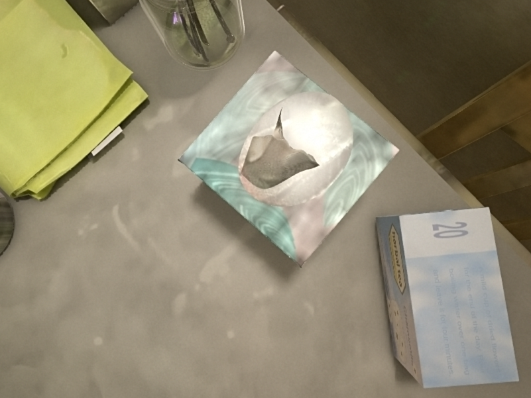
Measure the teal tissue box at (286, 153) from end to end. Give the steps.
Actual span ≈ 11.2 cm
Opposite edges: (228, 102), (349, 208)
Span in the image = √((349 − 228)² + (208 − 102)²) = 161 px
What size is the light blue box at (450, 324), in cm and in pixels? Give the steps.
Actual span ≈ 12.8 cm
Opposite edges: (435, 211), (459, 386)
Span in the image = √((459 − 435)² + (386 − 211)²) = 177 px
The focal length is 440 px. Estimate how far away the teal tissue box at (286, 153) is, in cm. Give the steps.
Depth = focal length × actual span ÷ span in the image = 440 × 11.2 ÷ 161 = 30.6 cm
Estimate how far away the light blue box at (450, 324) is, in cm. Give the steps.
Depth = focal length × actual span ÷ span in the image = 440 × 12.8 ÷ 177 = 31.8 cm
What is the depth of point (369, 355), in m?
0.408
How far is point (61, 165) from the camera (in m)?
0.430
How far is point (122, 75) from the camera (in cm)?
42.6
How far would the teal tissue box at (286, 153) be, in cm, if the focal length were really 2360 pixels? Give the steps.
Depth = focal length × actual span ÷ span in the image = 2360 × 11.2 ÷ 161 = 164.2 cm
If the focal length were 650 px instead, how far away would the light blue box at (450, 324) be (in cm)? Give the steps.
Depth = focal length × actual span ÷ span in the image = 650 × 12.8 ÷ 177 = 47.0 cm
